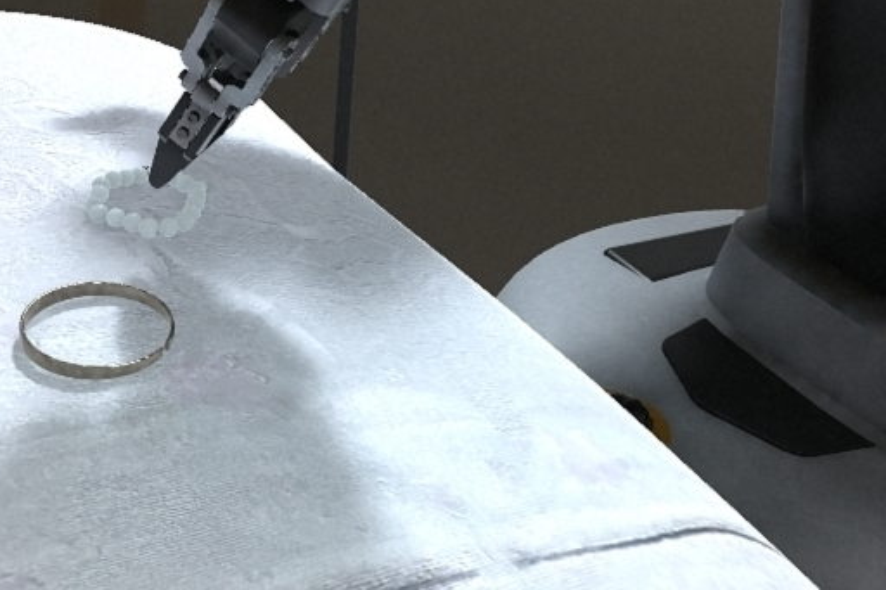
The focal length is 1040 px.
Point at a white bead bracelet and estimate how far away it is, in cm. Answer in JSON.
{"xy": [101, 211], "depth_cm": 52.7}
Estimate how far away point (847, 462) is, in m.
0.689
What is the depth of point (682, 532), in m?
0.396
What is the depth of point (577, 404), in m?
0.457
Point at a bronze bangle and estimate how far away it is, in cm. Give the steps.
Location: (49, 300)
Opposite edges: (19, 331), (174, 331)
Span in pixels = 174 − 19 = 155 px
Physical span ≈ 6.4 cm
Distance = focal length × physical span ÷ span in pixels = 1040 × 6.4 ÷ 155 = 42.9 cm
